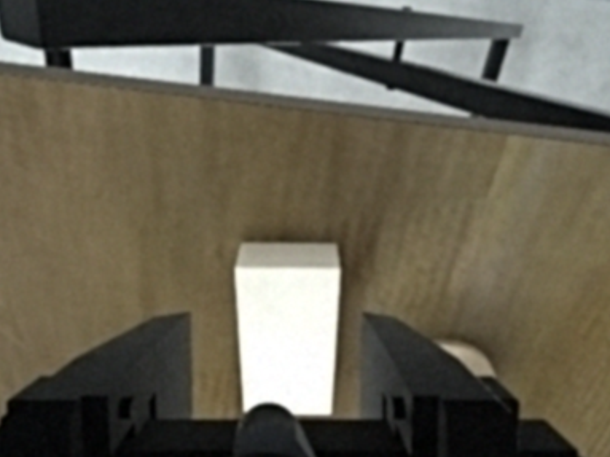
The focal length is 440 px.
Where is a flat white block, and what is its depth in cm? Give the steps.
Position in the image: (282, 277)
Edges: (238, 328), (336, 328)
Size in the image = 336 − 238 = 98 px
Actual size ≈ 3.0 cm
Distance from the camera = focal length × actual size ÷ size in the image = 440 × 3.0 ÷ 98 = 13.5 cm
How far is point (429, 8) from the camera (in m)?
0.753
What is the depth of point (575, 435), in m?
0.179
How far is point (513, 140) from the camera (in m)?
0.124
